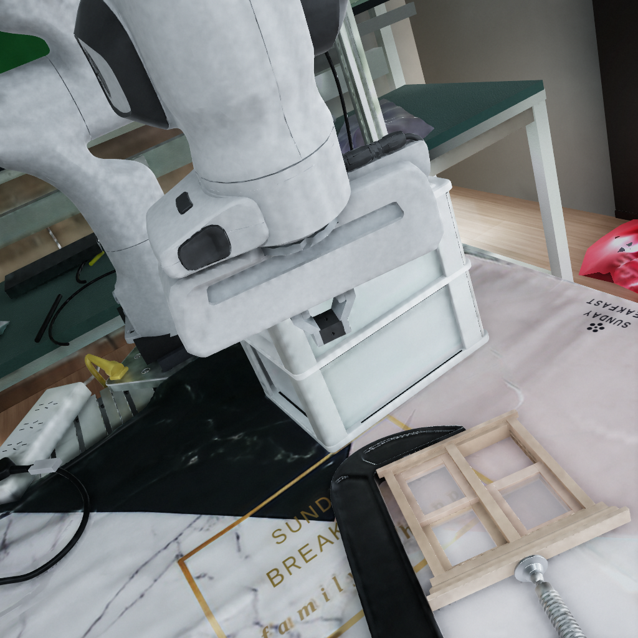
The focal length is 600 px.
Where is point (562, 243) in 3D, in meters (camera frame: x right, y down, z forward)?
(0.697, -0.215, 1.726)

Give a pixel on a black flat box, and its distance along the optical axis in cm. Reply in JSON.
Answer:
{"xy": [30, 271], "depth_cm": 152.5}

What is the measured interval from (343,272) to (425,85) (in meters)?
1.669

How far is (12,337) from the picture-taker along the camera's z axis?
125.1cm

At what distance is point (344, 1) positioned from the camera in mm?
400

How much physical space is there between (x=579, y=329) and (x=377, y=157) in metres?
0.382

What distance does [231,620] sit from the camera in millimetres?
501

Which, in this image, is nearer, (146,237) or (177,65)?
(177,65)

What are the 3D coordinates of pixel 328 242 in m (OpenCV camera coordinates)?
(0.006, -0.051, 0.403)

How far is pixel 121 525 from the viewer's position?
0.649 m

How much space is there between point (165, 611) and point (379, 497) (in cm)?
21.4

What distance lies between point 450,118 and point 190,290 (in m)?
1.291

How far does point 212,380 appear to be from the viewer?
807 millimetres

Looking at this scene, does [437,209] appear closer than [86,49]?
No

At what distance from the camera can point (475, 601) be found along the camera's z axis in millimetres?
444

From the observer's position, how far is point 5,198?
164.5cm

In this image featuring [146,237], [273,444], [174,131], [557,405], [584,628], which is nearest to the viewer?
[584,628]

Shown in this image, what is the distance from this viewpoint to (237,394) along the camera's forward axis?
2.565 ft

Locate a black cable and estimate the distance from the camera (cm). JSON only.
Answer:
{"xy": [22, 578], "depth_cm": 61.2}

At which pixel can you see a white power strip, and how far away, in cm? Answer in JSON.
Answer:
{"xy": [30, 435], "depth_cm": 82.1}
